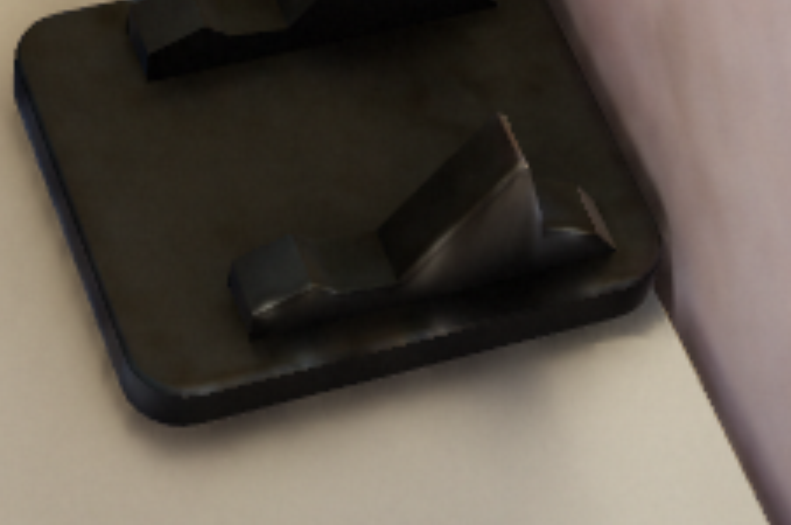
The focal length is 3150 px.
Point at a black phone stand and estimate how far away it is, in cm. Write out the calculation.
Location: (379, 124)
Endpoints: (70, 250), (576, 60)
Apparent size = sqrt((576 - 70)^2 + (250 - 60)^2) = 540 px
Actual size ≈ 11.1 cm
Distance from the camera = focal length * actual size / apparent size = 3150 * 11.1 / 540 = 64.8 cm
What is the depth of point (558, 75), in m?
0.632
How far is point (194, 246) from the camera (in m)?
0.595
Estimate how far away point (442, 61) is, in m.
0.629
